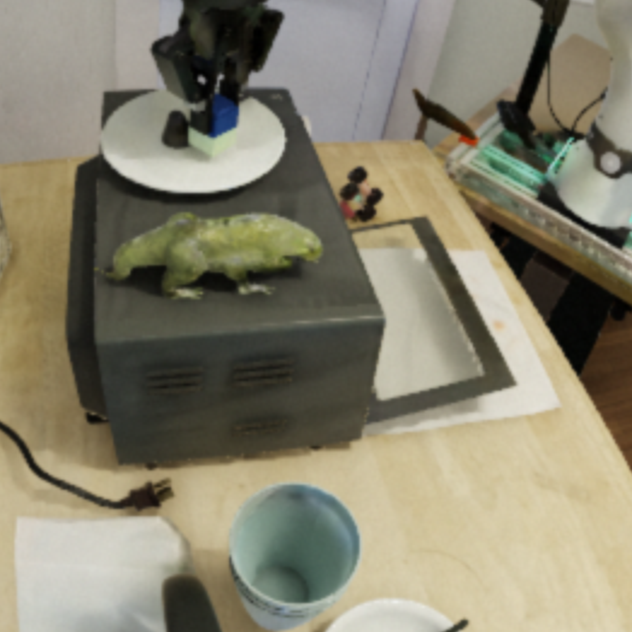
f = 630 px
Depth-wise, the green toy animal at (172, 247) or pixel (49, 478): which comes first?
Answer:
The nearer one is the green toy animal at (172, 247).
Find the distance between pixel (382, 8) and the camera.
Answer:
About 183.5 centimeters.
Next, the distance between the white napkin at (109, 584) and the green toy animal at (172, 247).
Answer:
I get 30.2 centimeters.
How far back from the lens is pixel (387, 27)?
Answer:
188.2 centimeters.
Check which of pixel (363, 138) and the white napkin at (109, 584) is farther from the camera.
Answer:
Pixel (363, 138) sits farther back.
